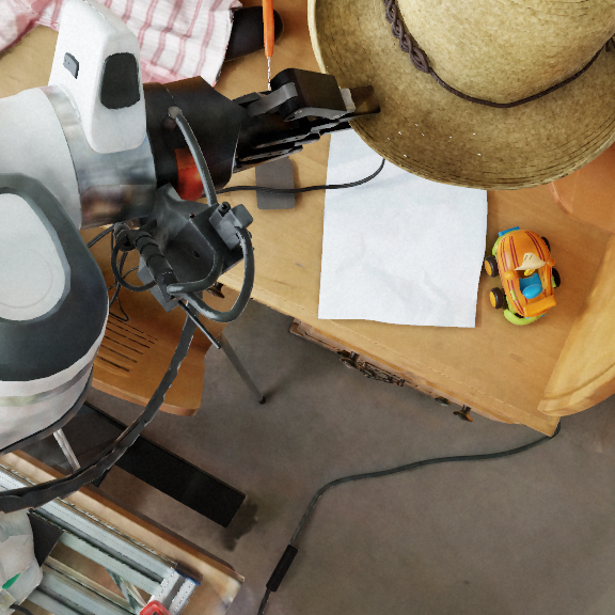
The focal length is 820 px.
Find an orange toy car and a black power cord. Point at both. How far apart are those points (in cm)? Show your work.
Orange toy car: pixel (539, 280), depth ≈ 108.1 cm
Black power cord: pixel (322, 186), depth ≈ 108.0 cm
Offset in the image plane ≈ 31.3 cm
Depth offset = 108.1 − 108.0 = 0.1 cm
Distance = √(offset in the image plane² + depth offset²) = √(31.3² + 0.1²) = 31.3 cm
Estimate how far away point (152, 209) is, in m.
0.51
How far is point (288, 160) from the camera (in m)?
1.08
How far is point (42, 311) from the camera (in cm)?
40.6
